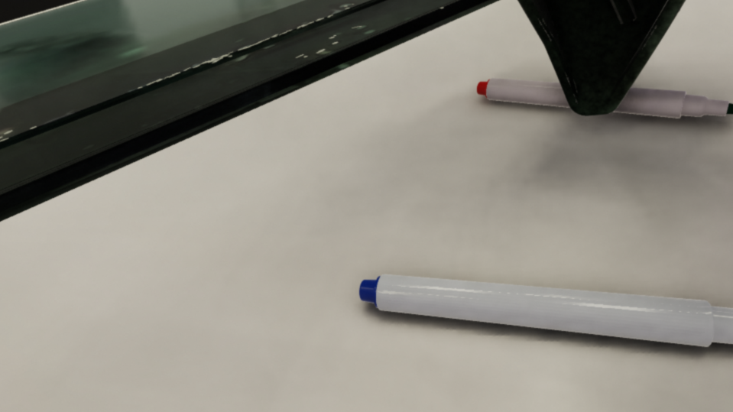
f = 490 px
The segment joining the white pen at pixel (677,105) and the spot at pixel (372,202) has a length of 10.7cm.
The white pen at pixel (677,105) sits 16.6cm from the camera.
Comparing the spot at pixel (19,179) and the spot at pixel (613,226), the smaller distance from the camera belongs to the spot at pixel (613,226).
The spot at pixel (372,202) is more remote from the camera than the spot at pixel (684,279) by 4.8cm.
Of the spot at pixel (671,287) and the spot at pixel (180,30), the camera is closer to the spot at pixel (671,287).
